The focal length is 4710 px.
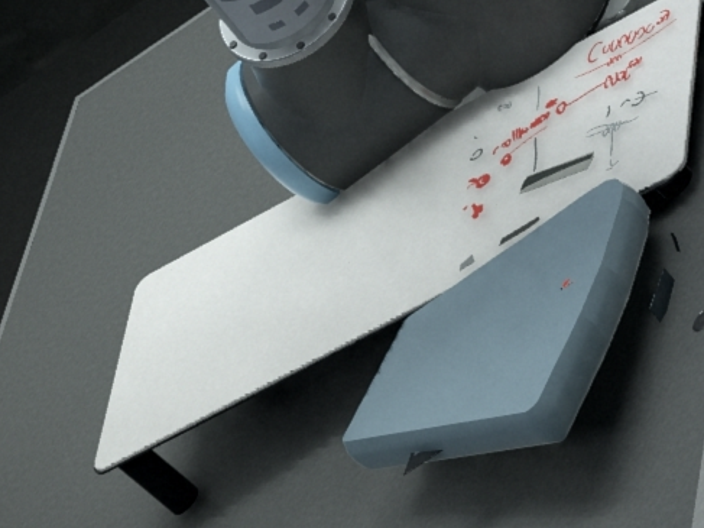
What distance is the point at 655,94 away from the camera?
2.854 m

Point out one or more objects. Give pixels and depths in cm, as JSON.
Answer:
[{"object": "small whiteboard", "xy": [224, 290], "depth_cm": 304.5}]

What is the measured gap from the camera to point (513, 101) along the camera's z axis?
2.966 metres

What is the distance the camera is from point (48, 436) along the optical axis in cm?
326.7

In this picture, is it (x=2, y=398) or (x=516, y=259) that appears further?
(x=2, y=398)

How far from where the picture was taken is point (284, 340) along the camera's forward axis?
294.5 cm

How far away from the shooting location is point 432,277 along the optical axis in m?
2.877

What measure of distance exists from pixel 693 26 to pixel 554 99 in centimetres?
10.6

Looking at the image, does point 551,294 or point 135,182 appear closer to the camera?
point 551,294

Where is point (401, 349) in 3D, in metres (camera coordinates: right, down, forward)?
(0.029, 0.051, 2.819)

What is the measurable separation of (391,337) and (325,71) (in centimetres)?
17.2

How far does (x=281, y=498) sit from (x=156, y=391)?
13.3cm

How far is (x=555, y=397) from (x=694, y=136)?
0.290 metres

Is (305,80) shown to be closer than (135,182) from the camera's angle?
Yes

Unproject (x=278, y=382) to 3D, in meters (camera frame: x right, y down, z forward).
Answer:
(-0.046, 0.073, 2.917)

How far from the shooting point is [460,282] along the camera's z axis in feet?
9.294

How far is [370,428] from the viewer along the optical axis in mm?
2752

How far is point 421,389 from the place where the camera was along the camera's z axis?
274.1cm
